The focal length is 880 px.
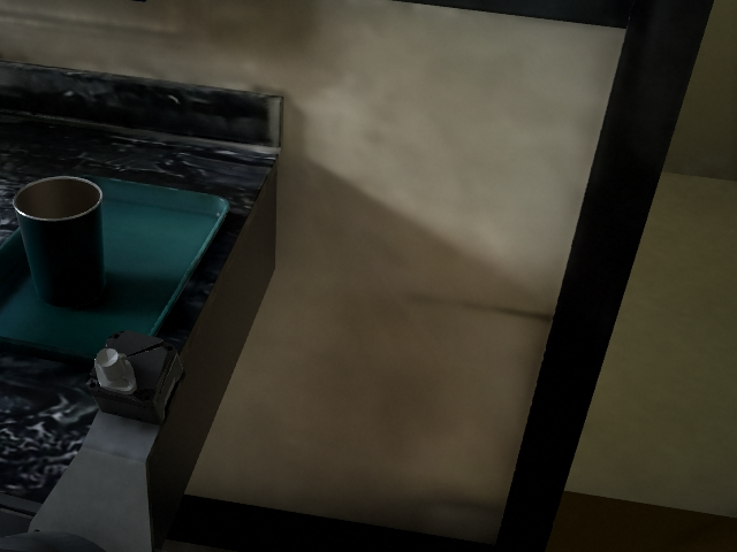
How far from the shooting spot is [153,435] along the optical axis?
324mm

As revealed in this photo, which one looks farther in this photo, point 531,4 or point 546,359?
point 546,359

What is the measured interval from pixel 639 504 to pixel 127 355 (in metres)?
1.62

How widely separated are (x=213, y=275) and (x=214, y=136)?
286 millimetres

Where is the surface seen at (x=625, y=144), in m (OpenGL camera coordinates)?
(0.304, 0.156, -1.041)

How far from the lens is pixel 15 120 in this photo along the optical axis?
111.5 centimetres

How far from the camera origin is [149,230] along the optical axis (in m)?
0.93

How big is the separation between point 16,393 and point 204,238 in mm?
269

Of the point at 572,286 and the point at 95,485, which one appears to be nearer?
the point at 95,485

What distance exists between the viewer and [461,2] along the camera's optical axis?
3.210 ft

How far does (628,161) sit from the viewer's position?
3.455ft

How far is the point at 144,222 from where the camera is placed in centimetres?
93.8

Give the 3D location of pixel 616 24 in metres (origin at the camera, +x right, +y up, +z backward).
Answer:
(0.273, 0.276, -0.968)

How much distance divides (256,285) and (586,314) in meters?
0.44

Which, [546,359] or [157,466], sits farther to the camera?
[546,359]

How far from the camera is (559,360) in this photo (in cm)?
123.8

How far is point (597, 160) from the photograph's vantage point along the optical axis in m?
1.06

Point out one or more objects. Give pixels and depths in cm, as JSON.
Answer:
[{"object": "dark teal cup", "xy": [71, 223], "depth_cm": 75.5}]
